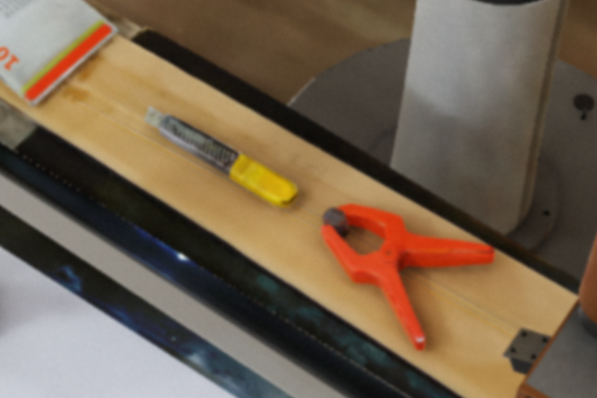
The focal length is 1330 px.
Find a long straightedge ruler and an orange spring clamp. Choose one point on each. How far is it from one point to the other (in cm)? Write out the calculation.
Long straightedge ruler: at (0, 176), depth ≈ 129.7 cm
Orange spring clamp: at (387, 226), depth ≈ 120.4 cm
Gap in the image plane ≈ 36.4 cm
Depth gap = 129.7 - 120.4 = 9.3 cm
Straight-line distance = √(gap in the image plane² + depth gap²) = √(36.4² + 9.3²) = 37.6 cm
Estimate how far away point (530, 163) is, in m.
1.599
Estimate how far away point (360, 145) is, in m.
1.795
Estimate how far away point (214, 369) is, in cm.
114.7
